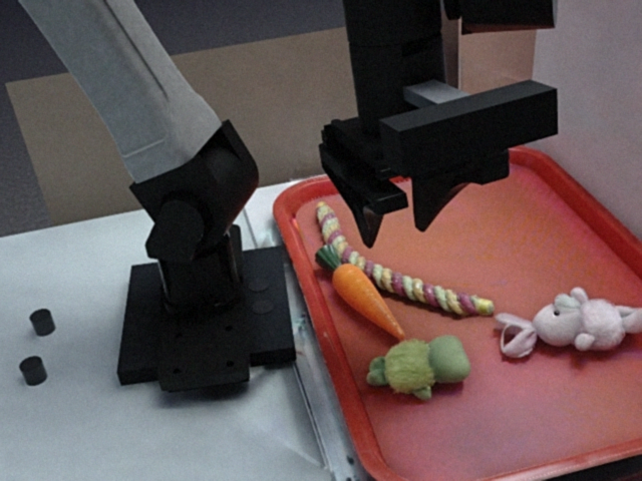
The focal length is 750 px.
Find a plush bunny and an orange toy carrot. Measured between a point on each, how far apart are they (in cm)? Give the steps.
Plush bunny: pixel (593, 325), depth ≈ 54.9 cm
Orange toy carrot: pixel (366, 300), depth ≈ 60.6 cm
Offset across the image ≈ 16.4 cm
Depth offset = 60.6 - 54.9 = 5.7 cm
Distance = √(offset across the image² + depth offset²) = √(16.4² + 5.7²) = 17.4 cm
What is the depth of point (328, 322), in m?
0.610
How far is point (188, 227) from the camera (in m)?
0.539
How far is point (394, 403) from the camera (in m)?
0.543
